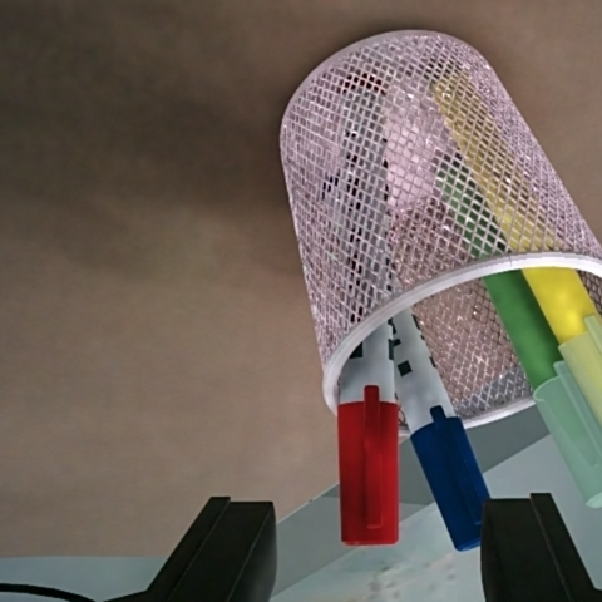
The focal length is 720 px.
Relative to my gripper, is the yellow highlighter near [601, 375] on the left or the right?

Right

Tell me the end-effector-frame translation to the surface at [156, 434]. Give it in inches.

Left by 5.2in, then down by 1.9in, then forward by 8.1in

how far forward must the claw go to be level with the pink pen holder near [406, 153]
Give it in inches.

4.1in

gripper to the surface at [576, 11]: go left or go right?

Right

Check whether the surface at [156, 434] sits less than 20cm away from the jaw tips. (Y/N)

N

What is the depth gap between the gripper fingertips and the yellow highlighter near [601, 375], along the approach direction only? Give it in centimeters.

3.6cm

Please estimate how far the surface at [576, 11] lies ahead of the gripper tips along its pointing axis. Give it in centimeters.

8.3cm

